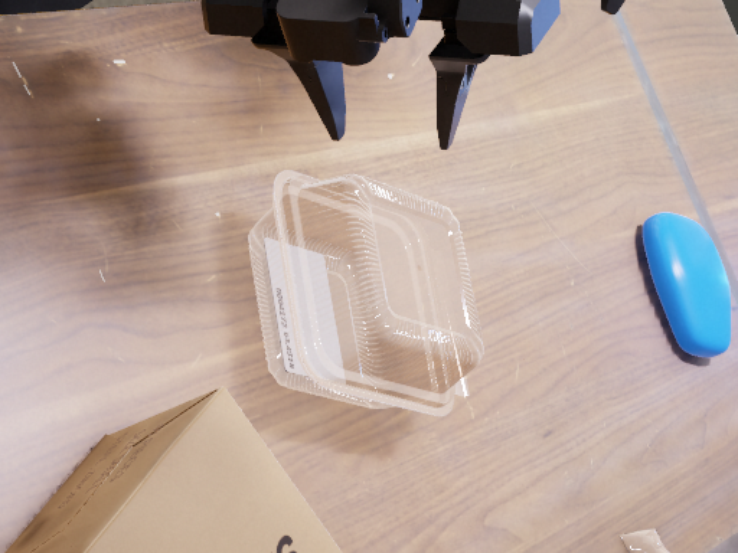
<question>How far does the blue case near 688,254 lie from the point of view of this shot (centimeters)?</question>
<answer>Maybe 165 centimetres.</answer>
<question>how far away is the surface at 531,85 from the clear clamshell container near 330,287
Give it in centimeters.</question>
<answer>I'd say 46 centimetres.</answer>
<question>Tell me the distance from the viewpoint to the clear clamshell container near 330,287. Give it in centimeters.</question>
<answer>About 122 centimetres.</answer>
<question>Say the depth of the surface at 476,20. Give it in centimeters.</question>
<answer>The camera is 110 centimetres from the surface at 476,20.</answer>
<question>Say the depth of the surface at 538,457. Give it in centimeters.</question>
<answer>The surface at 538,457 sits about 143 centimetres away.</answer>
